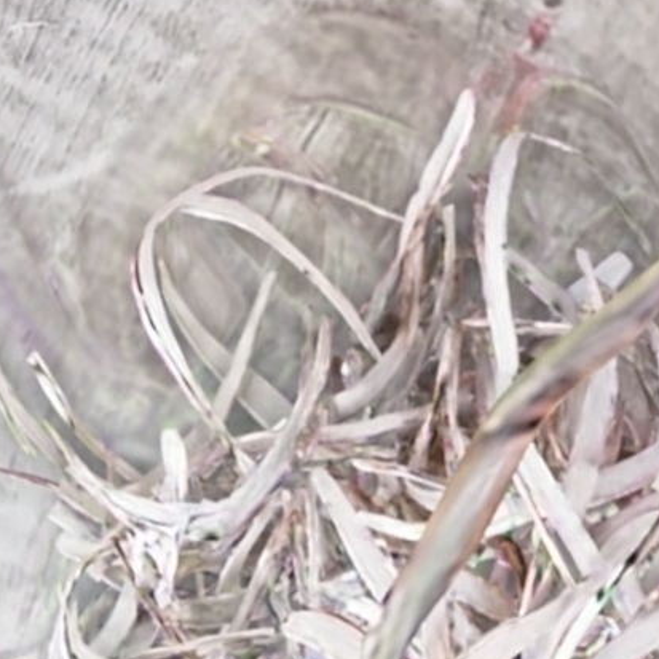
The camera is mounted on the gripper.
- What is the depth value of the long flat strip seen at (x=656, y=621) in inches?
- Approximately 6.0 inches.
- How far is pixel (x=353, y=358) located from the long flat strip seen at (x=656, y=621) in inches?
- I'd say 6.2 inches.
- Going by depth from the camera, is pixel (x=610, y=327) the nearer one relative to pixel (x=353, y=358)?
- Yep
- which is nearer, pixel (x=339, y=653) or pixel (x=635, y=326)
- I'd say pixel (x=635, y=326).
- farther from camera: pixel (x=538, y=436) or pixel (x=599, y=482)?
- I think pixel (x=538, y=436).
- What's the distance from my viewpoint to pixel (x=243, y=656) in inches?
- Around 11.0 inches.
